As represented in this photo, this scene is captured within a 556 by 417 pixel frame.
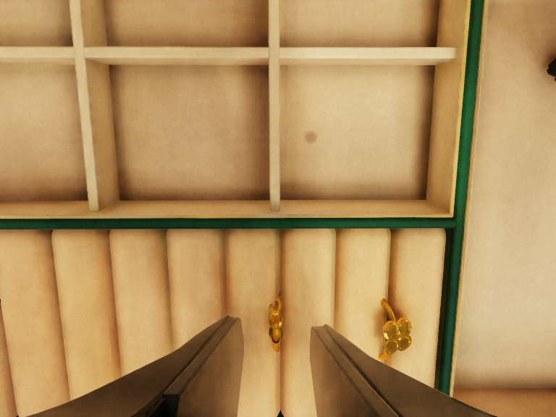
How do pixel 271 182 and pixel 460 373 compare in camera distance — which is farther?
pixel 460 373

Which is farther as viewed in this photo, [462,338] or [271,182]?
[462,338]

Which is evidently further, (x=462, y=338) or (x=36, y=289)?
(x=462, y=338)

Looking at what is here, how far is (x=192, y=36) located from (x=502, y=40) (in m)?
0.09

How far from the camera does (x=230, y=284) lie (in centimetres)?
12.2

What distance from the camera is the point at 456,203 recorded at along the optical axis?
0.379 ft

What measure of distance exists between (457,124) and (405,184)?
0.03 metres

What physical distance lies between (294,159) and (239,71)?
0.099 ft

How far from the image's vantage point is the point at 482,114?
0.13 m

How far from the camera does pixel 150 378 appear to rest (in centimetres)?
6.1

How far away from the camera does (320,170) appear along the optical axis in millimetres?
133

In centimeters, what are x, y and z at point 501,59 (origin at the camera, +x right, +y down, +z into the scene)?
(6.4, -4.3, 12.6)

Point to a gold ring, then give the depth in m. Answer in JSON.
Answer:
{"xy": [277, 319], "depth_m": 0.122}

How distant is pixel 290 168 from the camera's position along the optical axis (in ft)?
0.44

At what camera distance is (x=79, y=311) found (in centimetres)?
12.2

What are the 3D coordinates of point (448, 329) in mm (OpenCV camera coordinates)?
(48, 34, 123)

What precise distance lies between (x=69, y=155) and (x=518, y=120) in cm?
13.5

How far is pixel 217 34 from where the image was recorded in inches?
4.91
